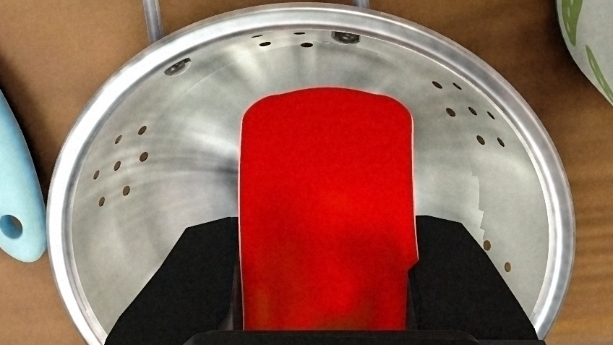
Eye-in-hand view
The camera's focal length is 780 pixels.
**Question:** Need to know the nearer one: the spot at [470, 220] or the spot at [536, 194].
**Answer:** the spot at [536, 194]

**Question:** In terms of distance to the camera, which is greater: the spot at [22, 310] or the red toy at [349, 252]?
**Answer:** the spot at [22, 310]

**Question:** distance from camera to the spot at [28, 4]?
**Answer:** 7 in

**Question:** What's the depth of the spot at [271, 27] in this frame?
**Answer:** 5 in

